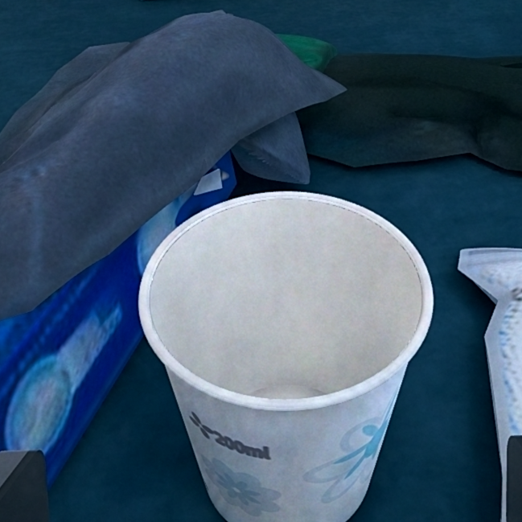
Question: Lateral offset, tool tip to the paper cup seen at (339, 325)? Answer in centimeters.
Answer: 2 cm right.

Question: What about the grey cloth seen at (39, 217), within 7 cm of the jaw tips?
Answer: No.

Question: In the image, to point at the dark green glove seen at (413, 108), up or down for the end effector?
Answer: Up.

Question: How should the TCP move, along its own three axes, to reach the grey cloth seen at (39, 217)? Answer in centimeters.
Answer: 7 cm left; 4 cm up; 9 cm forward.

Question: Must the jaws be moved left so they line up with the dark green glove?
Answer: No.

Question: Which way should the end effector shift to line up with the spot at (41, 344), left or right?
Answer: Left.

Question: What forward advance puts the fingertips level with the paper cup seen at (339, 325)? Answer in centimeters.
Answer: 9 cm.

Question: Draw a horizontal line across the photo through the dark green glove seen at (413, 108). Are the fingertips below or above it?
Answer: Below.

